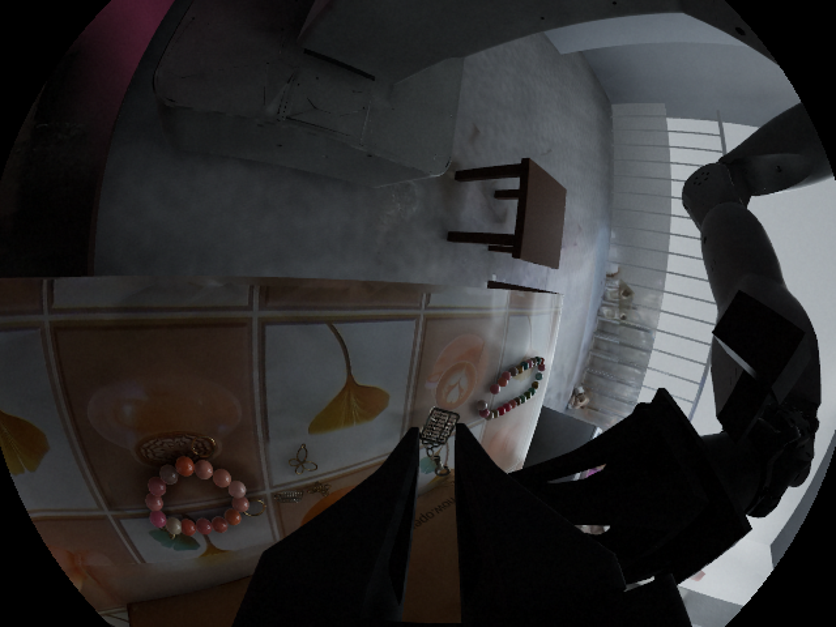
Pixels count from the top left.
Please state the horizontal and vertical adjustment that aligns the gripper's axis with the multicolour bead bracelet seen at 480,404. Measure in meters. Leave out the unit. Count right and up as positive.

0.039, -0.079

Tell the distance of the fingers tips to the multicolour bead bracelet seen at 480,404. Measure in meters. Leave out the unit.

0.152

